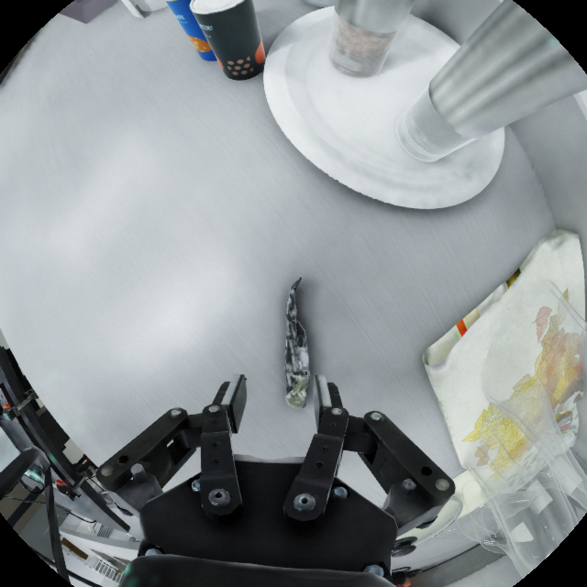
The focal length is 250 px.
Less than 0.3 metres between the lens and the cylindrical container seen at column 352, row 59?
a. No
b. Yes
b. Yes
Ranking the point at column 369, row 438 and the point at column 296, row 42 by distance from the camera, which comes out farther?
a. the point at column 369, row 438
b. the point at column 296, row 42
b. the point at column 296, row 42
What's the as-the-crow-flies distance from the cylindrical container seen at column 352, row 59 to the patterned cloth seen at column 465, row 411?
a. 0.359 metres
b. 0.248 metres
a. 0.359 metres
